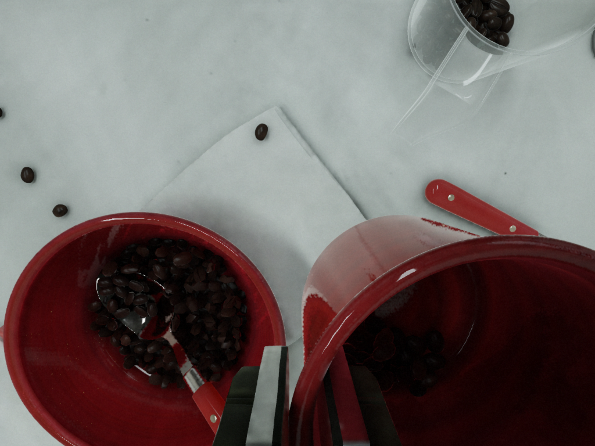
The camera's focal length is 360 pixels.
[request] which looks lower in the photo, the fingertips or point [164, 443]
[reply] Point [164, 443]
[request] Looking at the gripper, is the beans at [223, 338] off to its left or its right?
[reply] Left
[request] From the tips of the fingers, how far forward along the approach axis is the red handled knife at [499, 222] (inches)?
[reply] 6.2 in
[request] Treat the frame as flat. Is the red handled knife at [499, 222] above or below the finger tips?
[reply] Above
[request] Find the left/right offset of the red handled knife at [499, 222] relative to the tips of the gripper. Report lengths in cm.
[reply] Right: 13.9 cm
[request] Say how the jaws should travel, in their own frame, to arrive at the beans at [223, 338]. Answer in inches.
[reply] Left: 2.1 in / down: 2.5 in / forward: 5.8 in
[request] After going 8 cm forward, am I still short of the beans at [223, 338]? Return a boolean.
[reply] True
